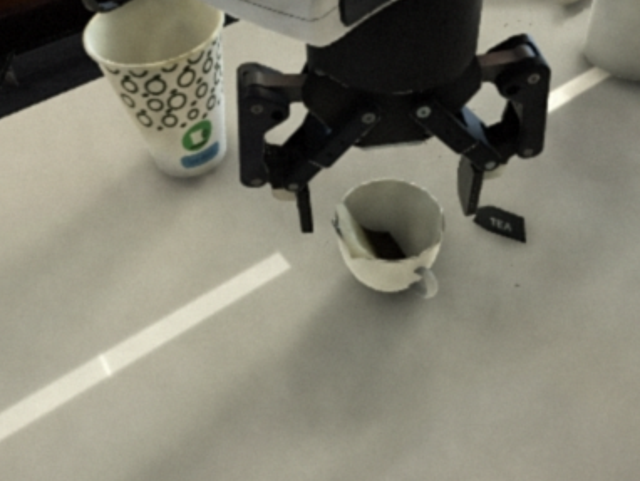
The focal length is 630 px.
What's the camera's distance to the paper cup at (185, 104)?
Approx. 39.0 cm

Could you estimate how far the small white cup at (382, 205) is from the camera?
Approx. 38.8 cm

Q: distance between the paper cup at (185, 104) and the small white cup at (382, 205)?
Approx. 13.9 cm

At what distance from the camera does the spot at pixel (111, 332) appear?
Approx. 38.2 cm

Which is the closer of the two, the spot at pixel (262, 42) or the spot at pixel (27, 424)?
The spot at pixel (27, 424)

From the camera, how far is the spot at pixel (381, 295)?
Approx. 38.7 cm

